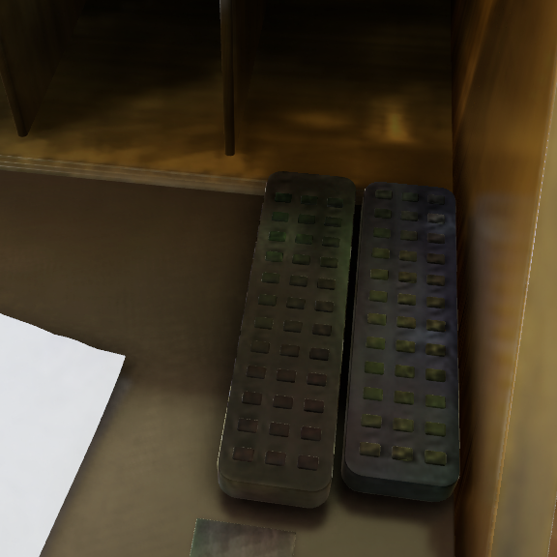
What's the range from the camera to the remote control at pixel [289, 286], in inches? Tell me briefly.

Looks like 15.4 inches.

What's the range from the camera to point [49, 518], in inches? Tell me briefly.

Looks like 13.3 inches.

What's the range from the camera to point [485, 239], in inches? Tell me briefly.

Looks like 14.5 inches.

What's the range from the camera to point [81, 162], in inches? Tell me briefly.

Looks like 18.1 inches.

